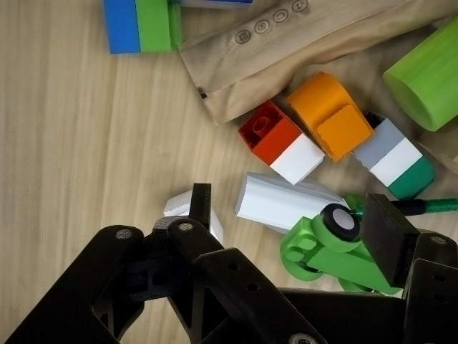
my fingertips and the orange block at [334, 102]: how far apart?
10.1 centimetres.
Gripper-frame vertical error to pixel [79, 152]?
Down: 1.5 centimetres.
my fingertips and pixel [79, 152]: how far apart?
18.7 centimetres.
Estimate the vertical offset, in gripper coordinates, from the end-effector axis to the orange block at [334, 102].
Up: 3.0 centimetres.
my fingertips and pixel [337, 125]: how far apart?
9.4 centimetres.
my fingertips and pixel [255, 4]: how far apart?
15.6 centimetres.
